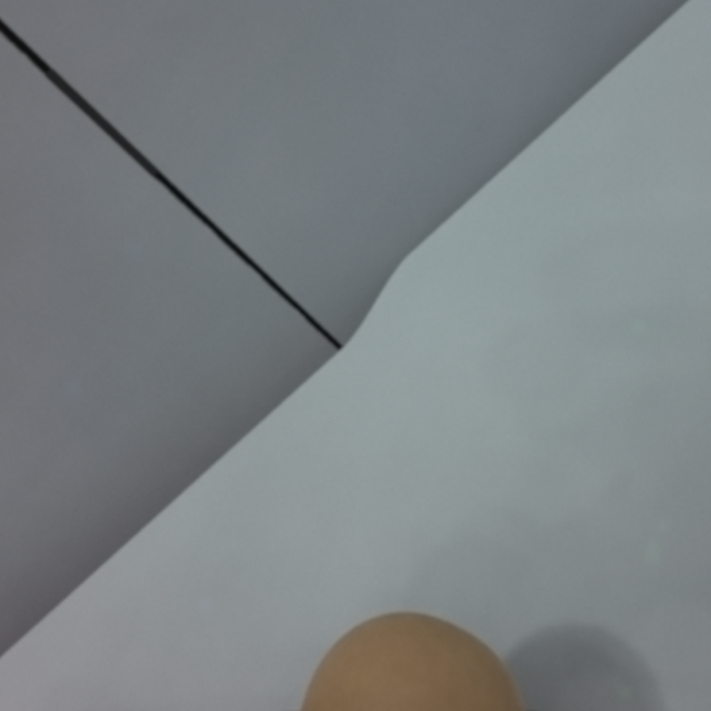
How far back from the lens is the spot at x=633, y=76, in m? Use a full sentence. -> The distance between the lens and the spot at x=633, y=76 is 0.359m.
Can you tell me whether the spot at x=73, y=65 or the spot at x=310, y=452 is closer to the camera? Use a full sentence. -> Of the spot at x=310, y=452 and the spot at x=73, y=65, the one nearer the lens is the spot at x=73, y=65.
How far does the spot at x=355, y=163 sit from the spot at x=628, y=444, in m? Tell me briefly. -> Straight-line distance, the spot at x=628, y=444 to the spot at x=355, y=163: 0.197m.
Distance of the spot at x=217, y=138 from the lens, in m? Use a full sentence. -> From where the picture was taken, the spot at x=217, y=138 is about 0.318m away.
Where along the depth axis is the spot at x=355, y=163, counting from the camera, in m? Use a full sentence. -> The spot at x=355, y=163 is at a depth of 0.352m.
